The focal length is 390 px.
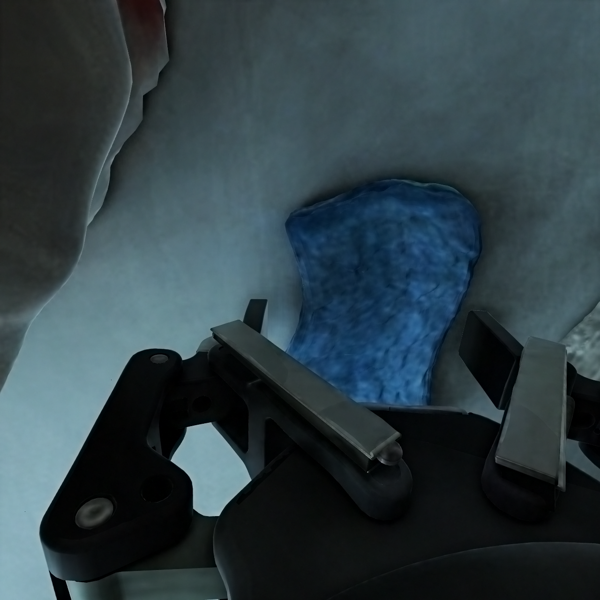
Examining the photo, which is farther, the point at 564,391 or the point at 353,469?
the point at 564,391

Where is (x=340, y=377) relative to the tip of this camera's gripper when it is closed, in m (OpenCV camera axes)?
(-0.010, 0.026, -0.009)

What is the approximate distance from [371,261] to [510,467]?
0.262 feet

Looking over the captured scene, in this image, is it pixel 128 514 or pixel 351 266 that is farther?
pixel 351 266

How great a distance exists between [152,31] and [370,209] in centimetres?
8.2

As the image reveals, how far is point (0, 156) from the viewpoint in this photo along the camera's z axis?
0.221ft

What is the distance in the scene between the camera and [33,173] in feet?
0.242

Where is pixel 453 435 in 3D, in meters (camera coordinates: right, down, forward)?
(0.035, 0.031, 0.091)

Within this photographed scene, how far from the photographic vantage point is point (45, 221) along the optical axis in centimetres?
8.0

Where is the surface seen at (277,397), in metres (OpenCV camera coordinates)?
(-0.005, 0.022, 0.089)

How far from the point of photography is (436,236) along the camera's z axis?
130 millimetres

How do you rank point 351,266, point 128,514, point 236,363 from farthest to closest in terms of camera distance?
point 351,266, point 236,363, point 128,514

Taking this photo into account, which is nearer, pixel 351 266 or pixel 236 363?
pixel 236 363

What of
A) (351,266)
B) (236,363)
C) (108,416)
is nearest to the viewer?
(108,416)

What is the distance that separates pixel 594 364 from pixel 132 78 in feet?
0.659

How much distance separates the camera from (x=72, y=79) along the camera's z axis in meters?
0.076

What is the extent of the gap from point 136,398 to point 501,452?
0.078 metres

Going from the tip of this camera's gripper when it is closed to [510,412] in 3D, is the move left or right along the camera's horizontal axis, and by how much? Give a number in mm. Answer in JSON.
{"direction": "right", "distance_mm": 17}

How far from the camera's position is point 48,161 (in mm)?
76

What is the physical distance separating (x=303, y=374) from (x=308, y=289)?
54mm

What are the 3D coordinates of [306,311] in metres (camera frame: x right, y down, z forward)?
(0.003, 0.004, 0.148)

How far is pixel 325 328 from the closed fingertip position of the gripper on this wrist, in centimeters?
2.8

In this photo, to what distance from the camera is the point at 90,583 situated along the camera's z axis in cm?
6.4

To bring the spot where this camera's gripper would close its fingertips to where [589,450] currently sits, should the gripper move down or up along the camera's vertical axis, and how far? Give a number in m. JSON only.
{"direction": "down", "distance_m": 0.039}

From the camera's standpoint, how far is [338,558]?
6.3 cm

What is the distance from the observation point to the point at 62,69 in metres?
0.074

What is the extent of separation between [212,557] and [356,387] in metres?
0.105
